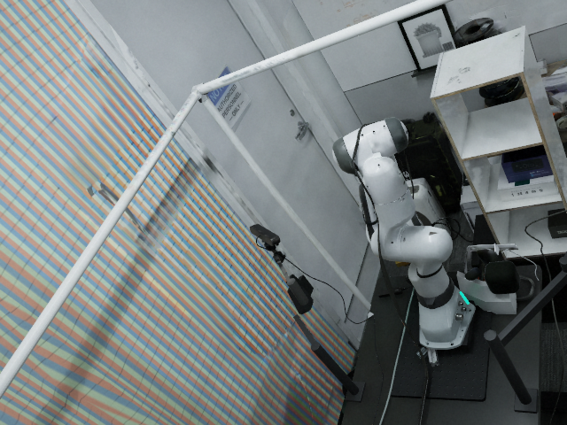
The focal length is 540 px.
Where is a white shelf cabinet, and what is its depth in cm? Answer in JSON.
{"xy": [492, 60], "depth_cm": 187.7}
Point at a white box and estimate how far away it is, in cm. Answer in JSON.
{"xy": [530, 192], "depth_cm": 213.5}
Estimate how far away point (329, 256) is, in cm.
242.6
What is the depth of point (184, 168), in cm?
208.9
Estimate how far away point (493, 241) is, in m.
2.507
